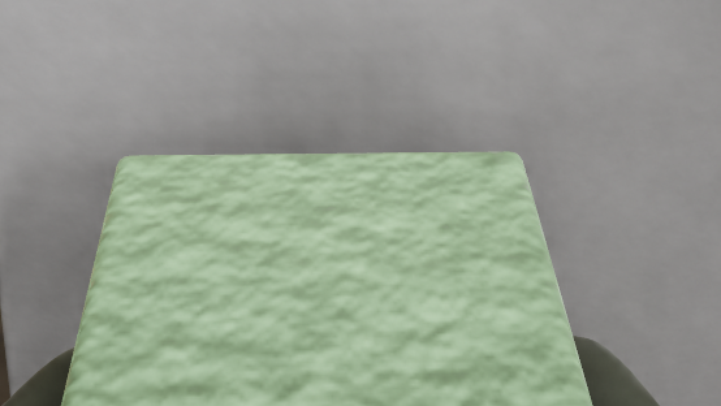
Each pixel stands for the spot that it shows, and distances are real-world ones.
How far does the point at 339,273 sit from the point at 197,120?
62mm

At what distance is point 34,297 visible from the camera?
0.150 metres

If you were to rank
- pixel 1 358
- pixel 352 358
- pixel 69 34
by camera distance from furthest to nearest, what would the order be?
pixel 1 358 → pixel 69 34 → pixel 352 358

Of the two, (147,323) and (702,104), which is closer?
(147,323)

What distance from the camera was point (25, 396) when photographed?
81 millimetres

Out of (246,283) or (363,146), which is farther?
(363,146)

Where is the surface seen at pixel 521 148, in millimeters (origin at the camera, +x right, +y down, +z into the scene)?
(20, -7, 139)

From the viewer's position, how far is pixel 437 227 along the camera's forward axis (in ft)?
0.267

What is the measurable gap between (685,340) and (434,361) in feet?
0.328

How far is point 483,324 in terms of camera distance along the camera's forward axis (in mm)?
73

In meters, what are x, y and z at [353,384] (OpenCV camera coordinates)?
(0.000, 0.012, 0.068)

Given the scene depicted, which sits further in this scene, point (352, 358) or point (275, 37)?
point (275, 37)

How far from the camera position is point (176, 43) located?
0.128m

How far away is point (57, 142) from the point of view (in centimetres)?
13.5

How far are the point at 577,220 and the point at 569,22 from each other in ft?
0.098

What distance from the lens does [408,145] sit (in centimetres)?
13.8

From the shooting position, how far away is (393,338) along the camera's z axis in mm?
72

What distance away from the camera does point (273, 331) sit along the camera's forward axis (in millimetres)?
72

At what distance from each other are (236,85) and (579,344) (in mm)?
59

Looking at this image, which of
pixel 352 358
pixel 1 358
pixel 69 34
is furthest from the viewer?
pixel 1 358

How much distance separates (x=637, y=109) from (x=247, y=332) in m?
0.079

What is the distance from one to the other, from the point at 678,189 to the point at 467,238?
72 mm

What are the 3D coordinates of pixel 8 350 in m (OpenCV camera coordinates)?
(-0.052, 0.022, 0.157)
